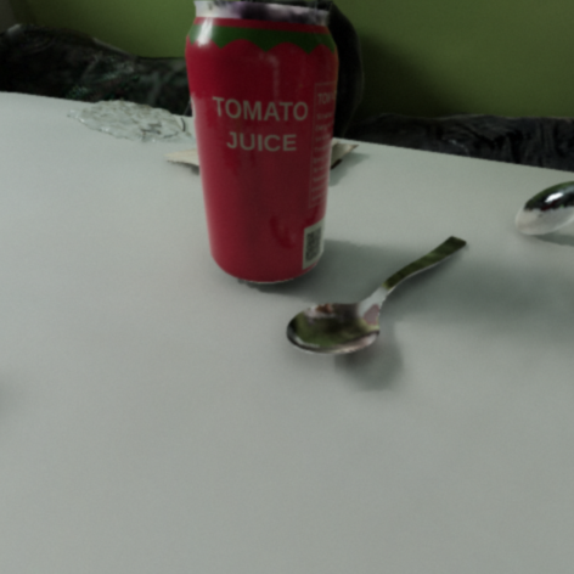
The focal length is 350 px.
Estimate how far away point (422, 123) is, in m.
0.791
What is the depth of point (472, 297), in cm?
19.0
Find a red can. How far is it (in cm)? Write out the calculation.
Location: (277, 156)
Edges: (243, 279), (266, 3)
Apparent size = √((266 - 243)² + (279 - 3)²) = 277 px
True size ≈ 11.6 cm
Depth = focal length · true size / apparent size = 350 · 11.6 / 277 = 14.7 cm
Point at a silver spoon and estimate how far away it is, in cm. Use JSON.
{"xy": [557, 201], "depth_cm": 23.2}
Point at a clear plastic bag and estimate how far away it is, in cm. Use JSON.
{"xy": [106, 117], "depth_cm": 42.8}
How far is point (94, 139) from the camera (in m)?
0.397
